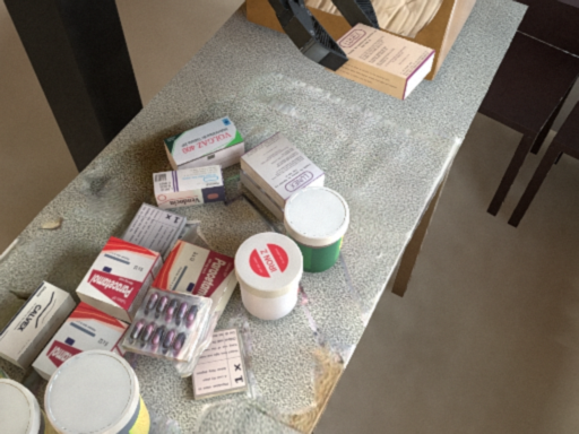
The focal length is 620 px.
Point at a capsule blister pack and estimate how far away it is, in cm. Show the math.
Position in the image: (165, 333)
Endpoints: (136, 310), (209, 343)
Apparent span = √((209 - 136)² + (343 - 310)²) = 80 px
True span ≈ 9.9 cm
Depth = focal length × true span / apparent span = 620 × 9.9 / 80 = 76.7 cm
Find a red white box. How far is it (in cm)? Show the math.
Position in the image: (184, 265)
Endpoints: (166, 258), (232, 292)
Apparent span = √((232 - 166)² + (292 - 258)²) = 74 px
True span ≈ 9.6 cm
Depth = focal length × true span / apparent span = 620 × 9.6 / 74 = 80.4 cm
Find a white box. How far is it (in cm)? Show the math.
Position in the image: (53, 302)
Endpoints: (18, 311), (50, 337)
Apparent span = √((50 - 18)² + (337 - 311)²) = 41 px
True span ≈ 5.0 cm
Depth = focal length × true span / apparent span = 620 × 5.0 / 41 = 75.6 cm
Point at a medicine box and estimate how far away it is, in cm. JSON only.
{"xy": [369, 48], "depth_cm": 69.7}
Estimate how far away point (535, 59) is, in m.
1.98
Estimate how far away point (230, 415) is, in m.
0.73
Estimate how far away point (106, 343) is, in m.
0.74
